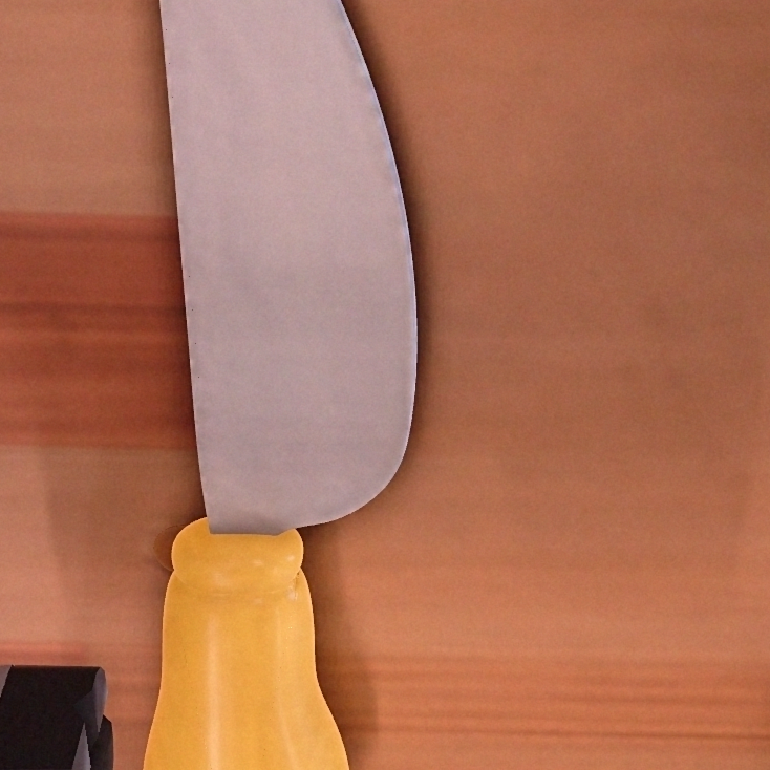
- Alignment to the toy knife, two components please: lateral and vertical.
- Jog 0.020m to the left and 0.034m up.
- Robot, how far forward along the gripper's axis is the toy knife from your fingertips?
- I'd say 0.009m.
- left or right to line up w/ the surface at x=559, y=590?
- My answer: right.
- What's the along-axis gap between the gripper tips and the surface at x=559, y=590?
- Roughly 0.018m ahead of the tips.
